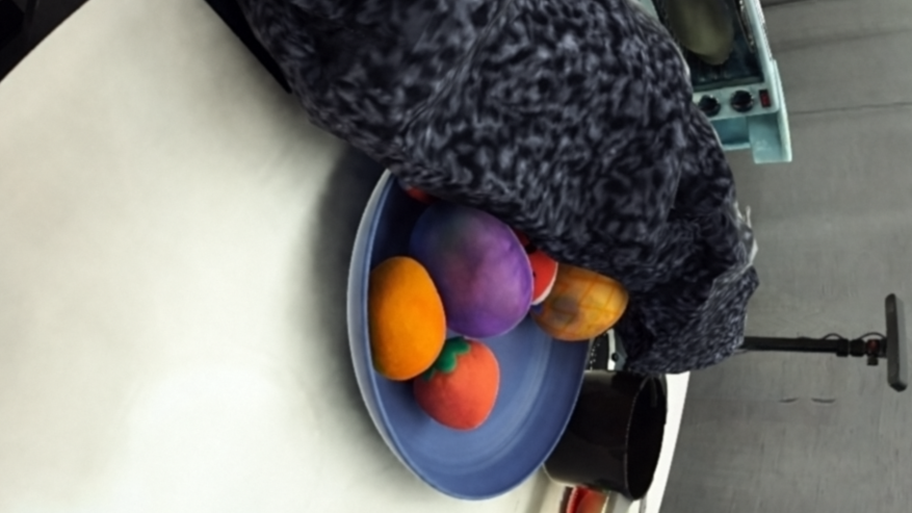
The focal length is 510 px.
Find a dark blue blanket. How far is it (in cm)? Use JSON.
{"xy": [521, 113], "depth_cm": 23.6}
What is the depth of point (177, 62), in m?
0.202
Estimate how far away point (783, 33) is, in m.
1.293
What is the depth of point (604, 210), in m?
0.271
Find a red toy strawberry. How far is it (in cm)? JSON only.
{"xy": [460, 383], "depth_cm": 26.3}
